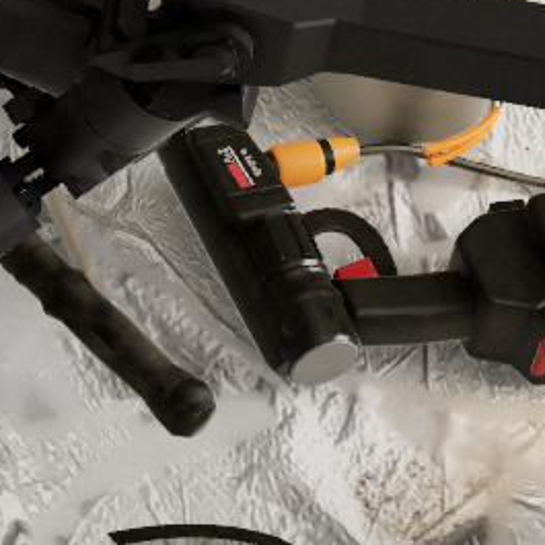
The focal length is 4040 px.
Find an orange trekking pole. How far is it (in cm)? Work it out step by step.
Location: (134, 348)
Opposite edges: (91, 353), (127, 316)
Span in pixels = √((127 - 91)² + (353 - 316)²) = 52 px
Physical span ≈ 2.7 cm
Depth = focal length · physical span / span in pixels = 4040 · 2.7 / 52 = 209.8 cm
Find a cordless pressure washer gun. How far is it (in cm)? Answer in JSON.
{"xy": [284, 307], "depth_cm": 227.8}
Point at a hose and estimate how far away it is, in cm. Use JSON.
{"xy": [506, 177], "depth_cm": 240.8}
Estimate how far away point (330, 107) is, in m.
2.427
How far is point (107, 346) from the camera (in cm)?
211.2
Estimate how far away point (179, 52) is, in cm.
189.0
